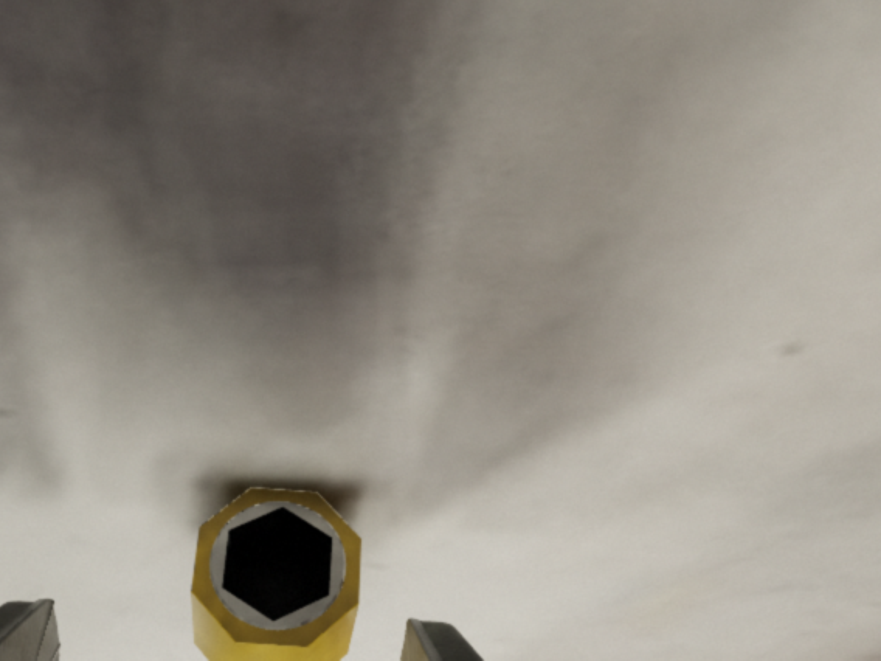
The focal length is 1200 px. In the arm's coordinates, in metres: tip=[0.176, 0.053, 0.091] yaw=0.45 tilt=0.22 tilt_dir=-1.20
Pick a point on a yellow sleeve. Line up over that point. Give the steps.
Yellow sleeve: at (286, 565)
Going straight down, the gripper lands at: (243, 471)
Error right in the picture ~ 0.006 m
Error up in the picture ~ -0.013 m
Picture right, in the arm's axes = (cos(yaw), sin(yaw)) = (cos(0.45), sin(0.45)) = (0.900, 0.435)
Picture up, in the arm's axes = (-sin(yaw), cos(yaw)) = (-0.435, 0.900)
Move = error right * picture right + error up * picture up = 0.006 * (0.900, 0.435) + (-0.013) * (-0.435, 0.900) = (0.011, -0.009) m
Target = tip + move = (0.176, 0.053) + (0.011, -0.009) = (0.187, 0.044) m
Distance to move = sqrt(0.011**2 + (-0.009)**2) = 0.014 m
Lined up already (within 0.02 m)? 0.014 < 0.02, so yes
